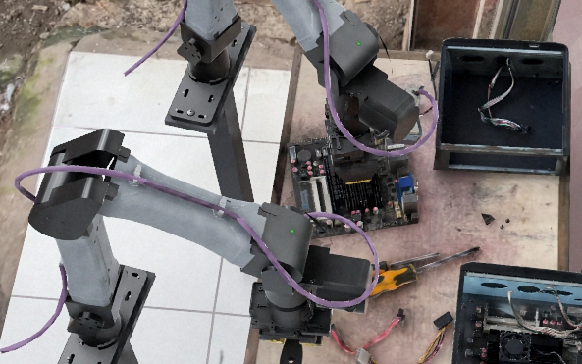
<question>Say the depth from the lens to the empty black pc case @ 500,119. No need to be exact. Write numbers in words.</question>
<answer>one hundred eighty-eight centimetres</answer>
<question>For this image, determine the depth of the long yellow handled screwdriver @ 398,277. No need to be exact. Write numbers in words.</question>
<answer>one hundred seventy-five centimetres</answer>
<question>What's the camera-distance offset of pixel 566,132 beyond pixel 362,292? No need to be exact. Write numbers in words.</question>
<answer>thirty-six centimetres</answer>
